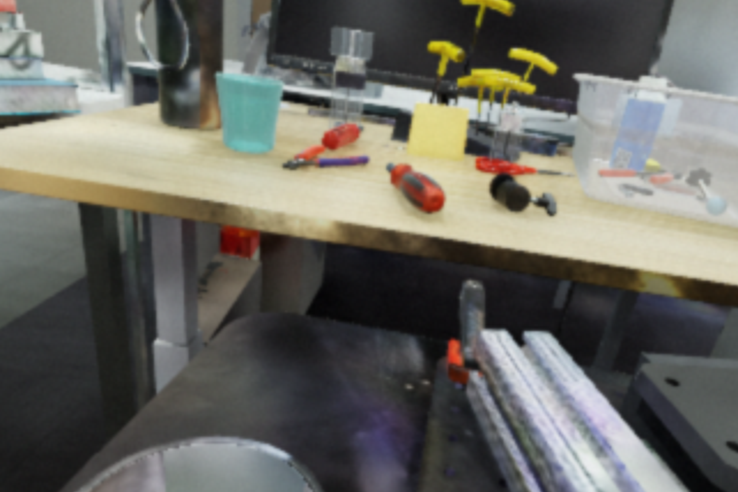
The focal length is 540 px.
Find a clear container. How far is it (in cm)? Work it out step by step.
Pixel: (711, 148)
Endpoints: (685, 217), (705, 92)
Span in the image = √((705 − 685)² + (217 − 92)²) = 127 px
True span ≈ 14.5 cm
Depth = focal length × true span ÷ span in the image = 540 × 14.5 ÷ 127 = 61.7 cm
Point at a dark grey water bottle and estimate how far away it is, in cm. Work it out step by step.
Pixel: (189, 5)
Endpoints: (138, 35), (222, 37)
Span in the image = √((222 − 138)² + (37 − 35)²) = 84 px
True span ≈ 10.0 cm
Depth = focal length × true span ÷ span in the image = 540 × 10.0 ÷ 84 = 64.3 cm
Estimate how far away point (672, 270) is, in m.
0.464
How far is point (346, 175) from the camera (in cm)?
60.6
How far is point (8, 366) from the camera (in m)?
1.461
